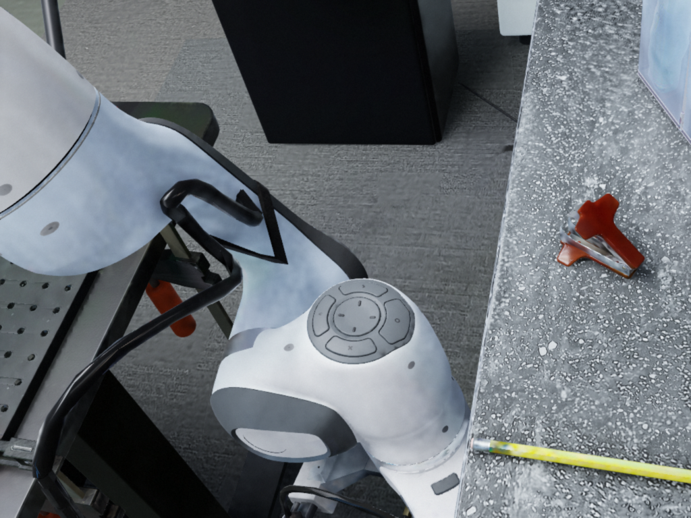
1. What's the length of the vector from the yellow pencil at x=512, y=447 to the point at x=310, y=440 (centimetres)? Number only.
16.1
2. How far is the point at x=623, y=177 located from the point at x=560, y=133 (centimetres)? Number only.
6.6
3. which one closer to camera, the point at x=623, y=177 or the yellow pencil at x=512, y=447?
yellow pencil at x=512, y=447
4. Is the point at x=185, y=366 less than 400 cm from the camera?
yes
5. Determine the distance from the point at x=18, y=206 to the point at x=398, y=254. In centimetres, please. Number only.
130.9
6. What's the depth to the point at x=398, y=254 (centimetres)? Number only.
172.8
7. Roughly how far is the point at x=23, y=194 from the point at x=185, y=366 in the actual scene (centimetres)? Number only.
125.5
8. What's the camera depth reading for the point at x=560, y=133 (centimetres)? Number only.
65.4
